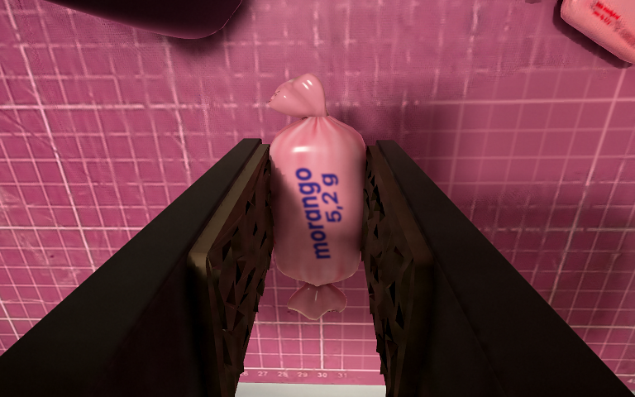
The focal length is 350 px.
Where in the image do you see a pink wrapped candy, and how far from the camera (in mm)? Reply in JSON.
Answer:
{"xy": [331, 249], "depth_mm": 77}

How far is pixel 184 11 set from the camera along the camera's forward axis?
9.3 centimetres

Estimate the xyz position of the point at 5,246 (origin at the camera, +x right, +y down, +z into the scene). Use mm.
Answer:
(-136, 21, 153)

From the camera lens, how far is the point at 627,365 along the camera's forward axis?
170 millimetres

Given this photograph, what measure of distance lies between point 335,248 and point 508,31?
0.09 metres

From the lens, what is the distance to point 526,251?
145mm

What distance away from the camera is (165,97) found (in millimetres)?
124

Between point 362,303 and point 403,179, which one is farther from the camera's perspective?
point 362,303

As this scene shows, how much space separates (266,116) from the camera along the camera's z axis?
12.6cm

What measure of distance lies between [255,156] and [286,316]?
4.56 inches

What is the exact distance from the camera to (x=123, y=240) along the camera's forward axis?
149mm

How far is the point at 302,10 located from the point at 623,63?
0.11 metres

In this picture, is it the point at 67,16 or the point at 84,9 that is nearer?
the point at 84,9

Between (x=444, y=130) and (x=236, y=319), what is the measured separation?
10.5 cm

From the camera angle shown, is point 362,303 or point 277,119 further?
point 362,303

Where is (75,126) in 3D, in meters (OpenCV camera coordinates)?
(-0.090, -0.027, 0.130)

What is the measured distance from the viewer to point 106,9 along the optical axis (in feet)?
0.25

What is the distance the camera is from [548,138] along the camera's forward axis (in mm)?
126
